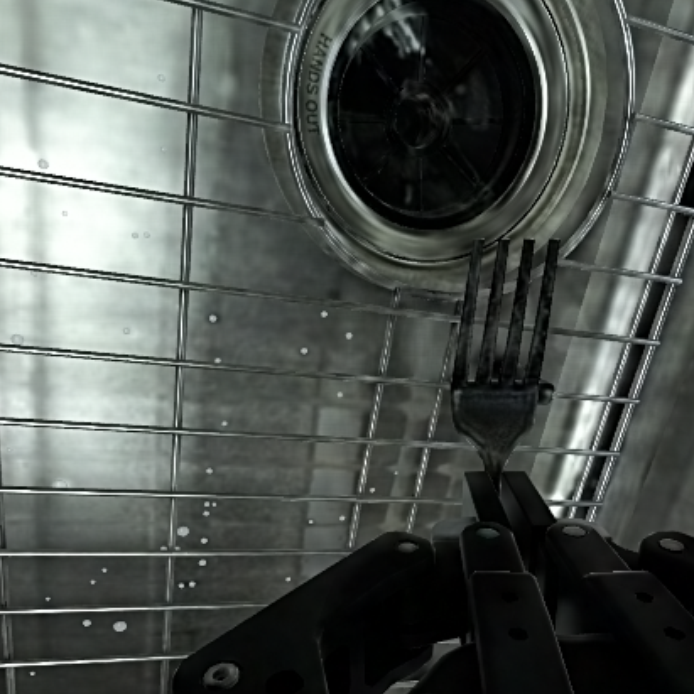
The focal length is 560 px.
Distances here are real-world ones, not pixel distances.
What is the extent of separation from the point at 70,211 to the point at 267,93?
0.083 m

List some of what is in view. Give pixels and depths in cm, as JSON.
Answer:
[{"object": "fork", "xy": [488, 414], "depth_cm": 16.6}]

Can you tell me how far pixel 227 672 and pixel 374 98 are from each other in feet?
0.765

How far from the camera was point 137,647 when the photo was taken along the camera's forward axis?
0.262 metres

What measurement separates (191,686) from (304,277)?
176 millimetres

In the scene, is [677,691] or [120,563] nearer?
[677,691]

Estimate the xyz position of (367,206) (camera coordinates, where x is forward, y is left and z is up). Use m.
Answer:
(0.240, -0.009, 0.057)

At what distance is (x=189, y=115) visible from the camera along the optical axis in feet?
0.598

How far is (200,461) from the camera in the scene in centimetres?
24.7

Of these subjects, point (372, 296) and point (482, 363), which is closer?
point (482, 363)

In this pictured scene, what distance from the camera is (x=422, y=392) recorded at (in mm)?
258

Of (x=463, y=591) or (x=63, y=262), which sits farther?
(x=63, y=262)

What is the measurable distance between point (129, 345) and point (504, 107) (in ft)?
0.624

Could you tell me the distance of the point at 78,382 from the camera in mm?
228

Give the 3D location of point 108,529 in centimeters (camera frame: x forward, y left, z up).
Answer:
(24.6, 10.5, -8.2)

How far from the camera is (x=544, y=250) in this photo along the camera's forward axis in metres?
0.250

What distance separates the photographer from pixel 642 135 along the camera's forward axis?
9.20 inches

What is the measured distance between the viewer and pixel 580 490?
0.252 m
